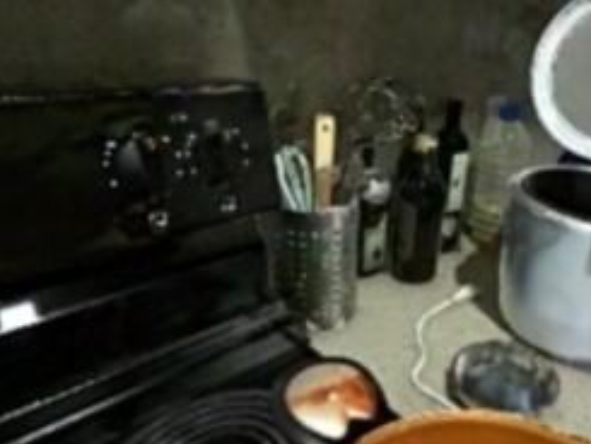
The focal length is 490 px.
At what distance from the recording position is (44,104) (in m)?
0.475

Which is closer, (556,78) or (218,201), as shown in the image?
(218,201)

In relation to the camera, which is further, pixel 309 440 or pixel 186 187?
pixel 186 187

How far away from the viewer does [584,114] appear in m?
0.689

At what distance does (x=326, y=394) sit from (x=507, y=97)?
93.4 centimetres

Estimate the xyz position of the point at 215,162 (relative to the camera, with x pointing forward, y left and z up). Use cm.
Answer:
(54.1, 7.2, 6.0)

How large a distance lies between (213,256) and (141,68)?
22.5 cm

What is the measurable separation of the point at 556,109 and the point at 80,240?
66.1 centimetres

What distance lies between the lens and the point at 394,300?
2.493 feet

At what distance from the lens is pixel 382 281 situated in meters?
0.816

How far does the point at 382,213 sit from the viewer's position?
78.4cm

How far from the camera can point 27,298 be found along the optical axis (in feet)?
1.808

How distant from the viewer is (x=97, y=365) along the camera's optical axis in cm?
57.3

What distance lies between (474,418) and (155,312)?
0.406 meters

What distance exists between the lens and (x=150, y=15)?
59.3cm

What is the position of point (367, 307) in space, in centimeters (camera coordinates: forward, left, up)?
(74.7, -11.8, -13.3)

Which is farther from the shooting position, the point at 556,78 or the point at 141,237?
the point at 556,78
